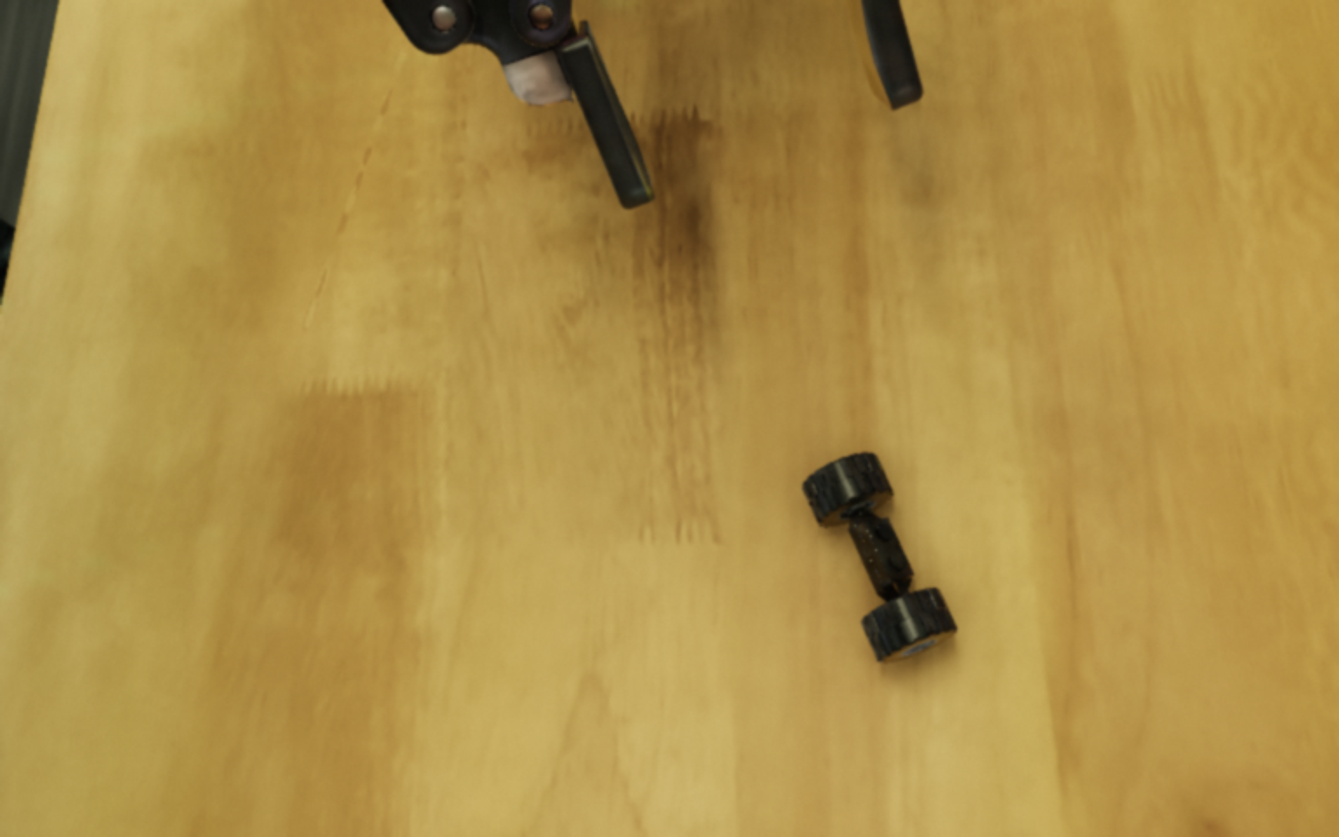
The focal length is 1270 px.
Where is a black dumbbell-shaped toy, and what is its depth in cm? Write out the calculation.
Location: (905, 630)
Edges: (832, 462), (921, 651)
Apparent size = sqrt((921 - 832)**2 + (651 - 462)**2) = 209 px
Real size ~ 5.1 cm
Distance from the camera = focal length * real size / apparent size = 1270 * 5.1 / 209 = 31.0 cm
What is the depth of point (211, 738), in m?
0.334
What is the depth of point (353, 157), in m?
0.393
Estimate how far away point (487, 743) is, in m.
0.323
